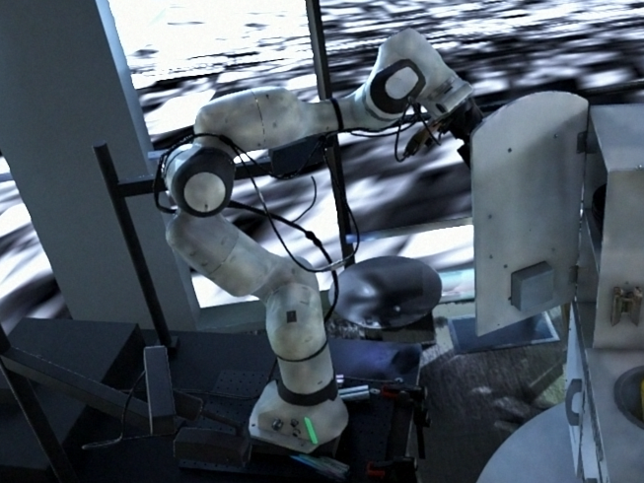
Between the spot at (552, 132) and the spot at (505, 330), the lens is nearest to the spot at (552, 132).
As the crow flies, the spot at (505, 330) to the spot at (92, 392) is 2.3 m.
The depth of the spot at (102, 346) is 1.9 m.
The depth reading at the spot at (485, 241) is 1.4 m.
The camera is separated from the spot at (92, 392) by 1.2 m.
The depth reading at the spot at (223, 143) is 1.2 m.
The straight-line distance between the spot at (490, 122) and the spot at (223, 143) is 0.5 m.
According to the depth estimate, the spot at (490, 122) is 1.3 m from the camera.
